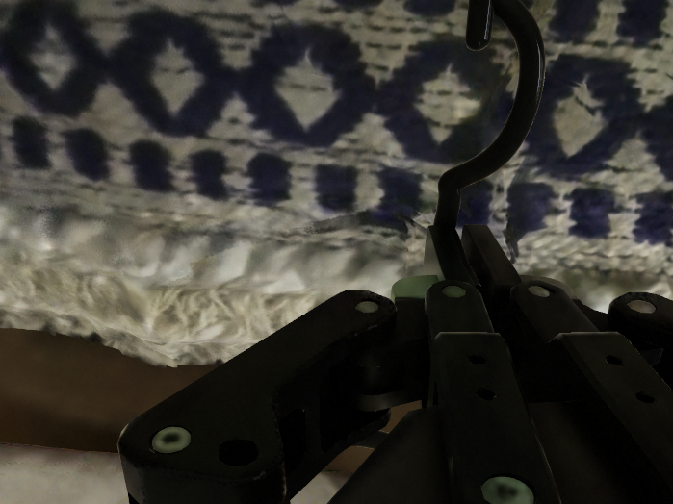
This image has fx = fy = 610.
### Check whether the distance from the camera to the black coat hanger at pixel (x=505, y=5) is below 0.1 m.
No.

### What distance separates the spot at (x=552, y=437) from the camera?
Maybe 0.091 m.

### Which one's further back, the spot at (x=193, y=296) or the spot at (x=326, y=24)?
That would be the spot at (x=193, y=296).

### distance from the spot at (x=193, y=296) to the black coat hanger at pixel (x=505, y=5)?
About 0.164 m, straight-line.

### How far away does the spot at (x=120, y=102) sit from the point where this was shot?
It's 0.209 m away.

